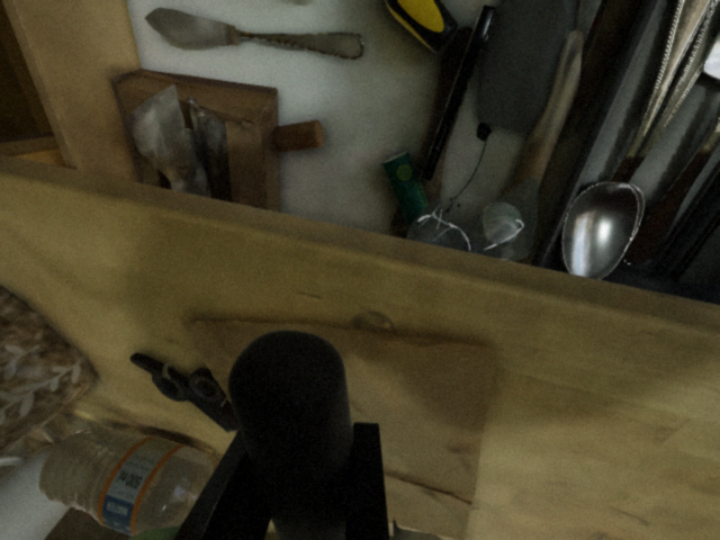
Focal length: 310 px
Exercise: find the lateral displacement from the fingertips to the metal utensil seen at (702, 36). 0.232 m right.
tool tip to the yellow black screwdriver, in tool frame 0.053 m right; 0.207 m up; 0.166 m forward.
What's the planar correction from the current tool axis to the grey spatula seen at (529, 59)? 0.140 m right; 0.185 m up.
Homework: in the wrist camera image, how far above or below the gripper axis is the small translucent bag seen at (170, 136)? 0.139 m up.
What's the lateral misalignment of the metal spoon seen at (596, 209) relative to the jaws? 0.212 m right.
